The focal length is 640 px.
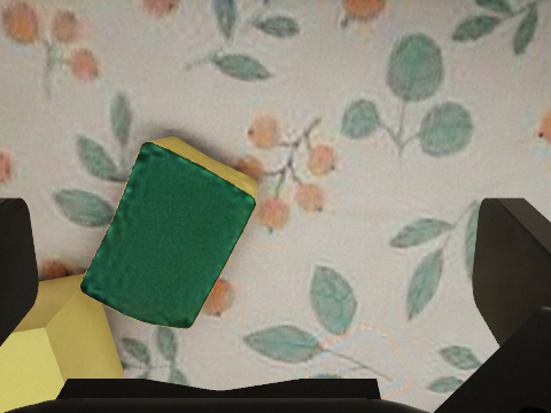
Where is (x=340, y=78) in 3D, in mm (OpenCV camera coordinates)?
(35, -68, 339)

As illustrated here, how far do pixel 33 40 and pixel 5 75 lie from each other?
0.084 ft

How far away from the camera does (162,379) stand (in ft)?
1.31

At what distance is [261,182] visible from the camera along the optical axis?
35.9 cm

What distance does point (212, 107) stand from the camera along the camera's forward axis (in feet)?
1.14

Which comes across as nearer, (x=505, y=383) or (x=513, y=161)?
(x=505, y=383)

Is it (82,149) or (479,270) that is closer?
(479,270)

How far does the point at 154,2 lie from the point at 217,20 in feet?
0.11

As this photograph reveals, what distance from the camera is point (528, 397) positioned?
0.05 metres

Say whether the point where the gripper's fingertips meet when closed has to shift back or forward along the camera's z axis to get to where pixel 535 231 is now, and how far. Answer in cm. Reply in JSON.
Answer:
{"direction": "back", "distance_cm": 3.0}

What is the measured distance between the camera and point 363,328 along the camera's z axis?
0.38 metres

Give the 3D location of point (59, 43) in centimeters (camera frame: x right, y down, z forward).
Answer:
(-11.5, -8.7, 34.3)

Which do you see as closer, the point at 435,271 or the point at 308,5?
the point at 308,5

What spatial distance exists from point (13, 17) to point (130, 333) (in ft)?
0.63

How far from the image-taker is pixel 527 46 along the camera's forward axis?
1.077 ft

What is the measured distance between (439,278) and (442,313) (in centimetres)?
2.3

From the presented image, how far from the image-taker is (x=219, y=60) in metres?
0.34

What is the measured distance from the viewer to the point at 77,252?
14.87 inches

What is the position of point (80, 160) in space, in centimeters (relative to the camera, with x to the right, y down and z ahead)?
(-10.9, -2.6, 36.1)

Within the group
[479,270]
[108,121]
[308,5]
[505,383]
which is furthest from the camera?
[108,121]

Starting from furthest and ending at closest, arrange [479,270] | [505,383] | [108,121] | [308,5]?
[108,121] > [308,5] > [479,270] > [505,383]

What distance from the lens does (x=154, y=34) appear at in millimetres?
338

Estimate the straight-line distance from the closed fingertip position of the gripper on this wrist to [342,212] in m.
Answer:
0.24

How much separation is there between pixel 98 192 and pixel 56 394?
0.11m

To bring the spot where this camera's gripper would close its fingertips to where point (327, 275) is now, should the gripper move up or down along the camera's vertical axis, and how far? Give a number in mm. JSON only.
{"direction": "down", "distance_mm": 35}

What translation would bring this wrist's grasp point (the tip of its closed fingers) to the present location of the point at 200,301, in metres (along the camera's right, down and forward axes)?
(-0.037, 0.046, 0.221)
